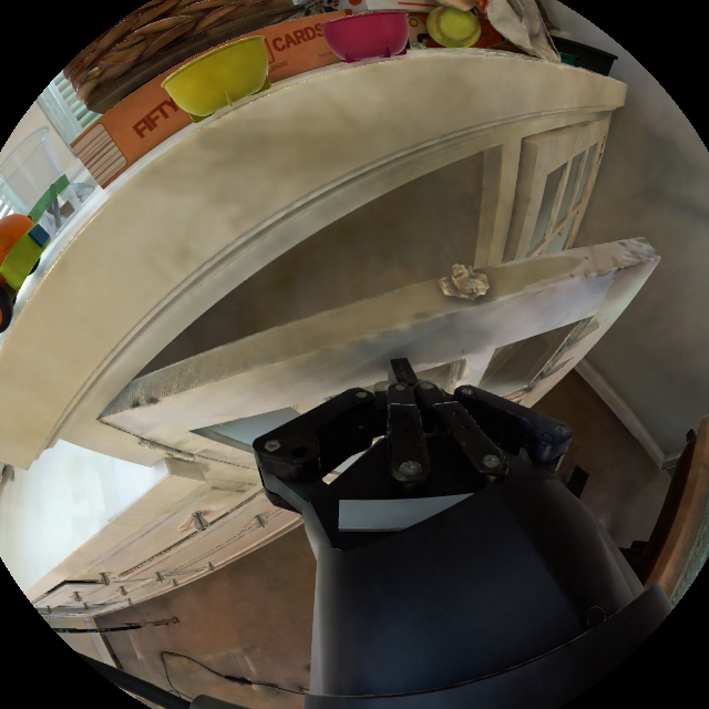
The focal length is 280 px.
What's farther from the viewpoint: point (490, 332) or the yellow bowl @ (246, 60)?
Point (490, 332).
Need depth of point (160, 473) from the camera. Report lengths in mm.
Roughly 241 millimetres.
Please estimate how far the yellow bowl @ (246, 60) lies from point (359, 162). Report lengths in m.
Roughly 0.088 metres.
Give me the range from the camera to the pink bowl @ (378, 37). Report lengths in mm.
Roughly 88 millimetres.
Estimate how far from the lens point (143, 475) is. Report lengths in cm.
Roughly 24.4 centimetres.
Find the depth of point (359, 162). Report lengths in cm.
Roughly 13.7 centimetres.
